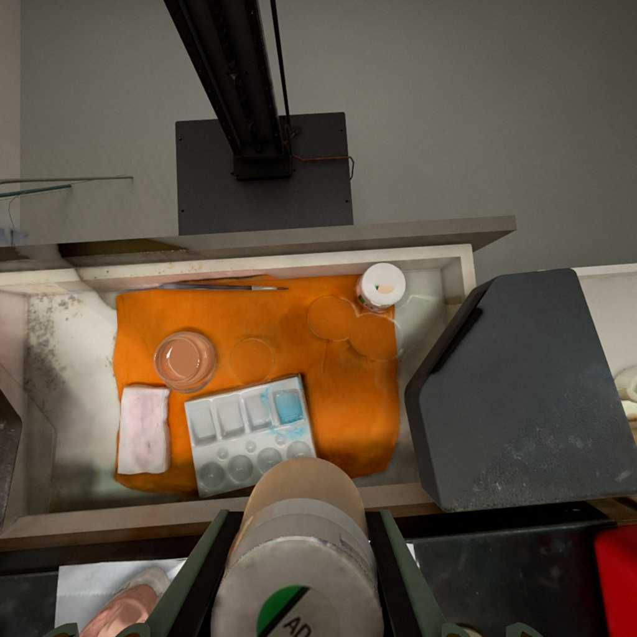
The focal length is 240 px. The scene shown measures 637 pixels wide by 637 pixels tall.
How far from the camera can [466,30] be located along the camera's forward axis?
3.907 feet

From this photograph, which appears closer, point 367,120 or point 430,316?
point 430,316

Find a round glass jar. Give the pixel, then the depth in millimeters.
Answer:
(191, 361), 353 millimeters

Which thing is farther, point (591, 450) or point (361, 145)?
point (361, 145)

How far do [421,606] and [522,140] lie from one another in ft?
5.604

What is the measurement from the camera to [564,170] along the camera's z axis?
1149 mm

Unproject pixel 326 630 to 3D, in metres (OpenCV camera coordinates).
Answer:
(0.003, 0.102, 0.080)

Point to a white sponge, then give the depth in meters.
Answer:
(141, 404), 0.346 meters

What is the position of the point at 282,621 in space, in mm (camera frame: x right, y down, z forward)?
(-12, 100, 80)

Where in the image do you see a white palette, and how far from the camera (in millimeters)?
(275, 434), 336 millimeters

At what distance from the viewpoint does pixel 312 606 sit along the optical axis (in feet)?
0.264

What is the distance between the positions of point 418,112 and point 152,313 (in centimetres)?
145.1

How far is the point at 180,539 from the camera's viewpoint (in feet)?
0.656

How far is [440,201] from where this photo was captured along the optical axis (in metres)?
1.135

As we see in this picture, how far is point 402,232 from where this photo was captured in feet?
0.982

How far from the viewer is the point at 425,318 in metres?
0.371

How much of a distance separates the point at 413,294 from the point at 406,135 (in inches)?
46.05

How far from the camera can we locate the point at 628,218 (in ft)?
3.728

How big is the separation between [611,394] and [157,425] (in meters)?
0.517

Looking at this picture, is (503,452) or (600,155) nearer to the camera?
(503,452)
